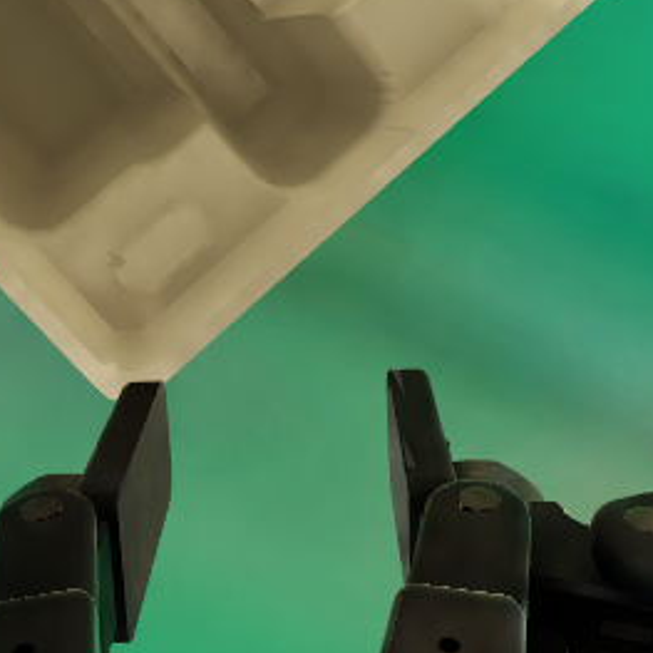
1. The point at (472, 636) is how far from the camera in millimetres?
91
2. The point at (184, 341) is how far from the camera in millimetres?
190
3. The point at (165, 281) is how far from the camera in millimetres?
199
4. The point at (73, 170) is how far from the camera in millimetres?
242
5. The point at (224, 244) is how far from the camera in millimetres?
201
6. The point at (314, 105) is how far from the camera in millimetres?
252
